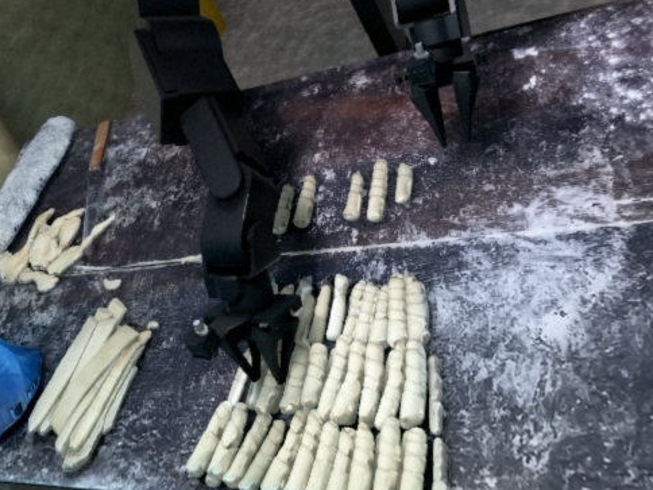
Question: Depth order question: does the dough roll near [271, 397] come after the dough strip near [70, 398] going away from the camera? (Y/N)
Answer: N

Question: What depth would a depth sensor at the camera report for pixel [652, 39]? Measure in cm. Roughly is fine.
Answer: roughly 79 cm

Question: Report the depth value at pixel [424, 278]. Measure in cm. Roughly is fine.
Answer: roughly 77 cm

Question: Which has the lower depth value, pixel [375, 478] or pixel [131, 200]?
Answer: pixel [375, 478]

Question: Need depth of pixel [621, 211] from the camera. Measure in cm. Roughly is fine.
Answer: roughly 70 cm

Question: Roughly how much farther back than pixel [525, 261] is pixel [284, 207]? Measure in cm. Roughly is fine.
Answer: roughly 20 cm

